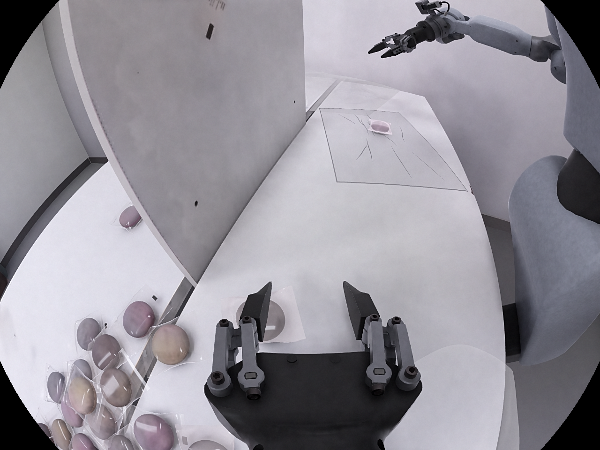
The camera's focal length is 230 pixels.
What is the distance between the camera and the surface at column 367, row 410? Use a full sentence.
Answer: The depth of the surface at column 367, row 410 is 6.3cm.
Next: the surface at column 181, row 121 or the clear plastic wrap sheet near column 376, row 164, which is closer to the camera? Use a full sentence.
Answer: Looking at the surface at column 181, row 121 and the clear plastic wrap sheet near column 376, row 164, what sits nearer the lens is the surface at column 181, row 121.
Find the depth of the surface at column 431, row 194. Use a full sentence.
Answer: The estimated depth of the surface at column 431, row 194 from the camera is 35.6cm.
